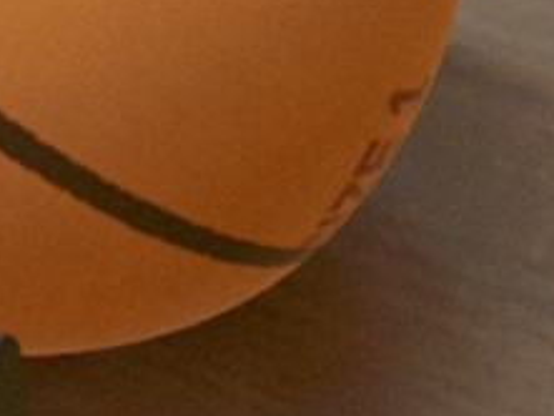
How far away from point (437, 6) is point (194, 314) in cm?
5.0

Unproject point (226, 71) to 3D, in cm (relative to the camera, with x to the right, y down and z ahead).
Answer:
(-0.5, -1.4, 12.6)

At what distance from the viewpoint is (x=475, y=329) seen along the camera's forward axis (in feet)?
0.602

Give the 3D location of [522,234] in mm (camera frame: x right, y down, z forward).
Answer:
(41, 4, 197)

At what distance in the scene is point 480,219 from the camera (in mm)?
201

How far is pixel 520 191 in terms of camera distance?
20.5cm

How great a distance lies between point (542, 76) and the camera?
0.228m

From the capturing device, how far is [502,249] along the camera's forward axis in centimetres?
19.5

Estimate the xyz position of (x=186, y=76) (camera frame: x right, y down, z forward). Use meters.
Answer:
(-0.009, -0.014, 0.124)

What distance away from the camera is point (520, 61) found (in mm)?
232

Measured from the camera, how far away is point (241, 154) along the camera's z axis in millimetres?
132

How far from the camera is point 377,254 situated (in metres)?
0.197

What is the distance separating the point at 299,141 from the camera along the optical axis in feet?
0.446
